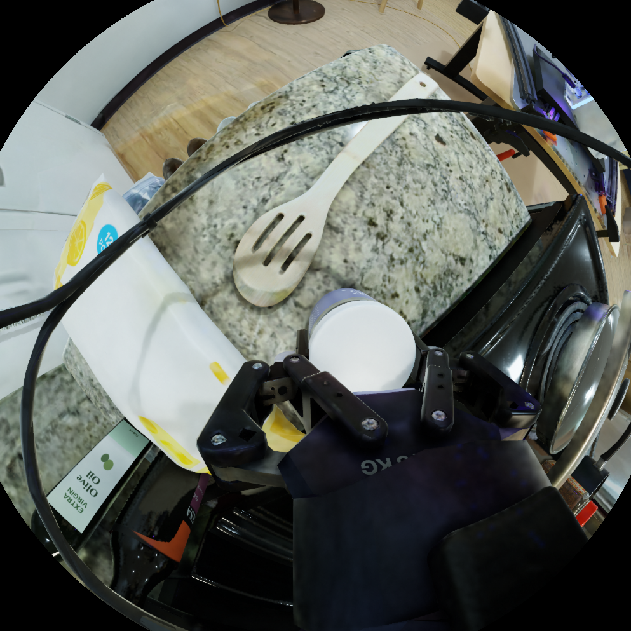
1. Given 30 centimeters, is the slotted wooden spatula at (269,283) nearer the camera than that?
Yes
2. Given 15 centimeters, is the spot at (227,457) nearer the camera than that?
Yes
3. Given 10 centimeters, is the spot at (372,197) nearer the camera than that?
No
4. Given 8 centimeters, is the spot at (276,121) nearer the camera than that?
No
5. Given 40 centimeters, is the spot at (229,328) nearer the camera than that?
Yes
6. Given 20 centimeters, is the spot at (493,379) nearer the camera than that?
Yes
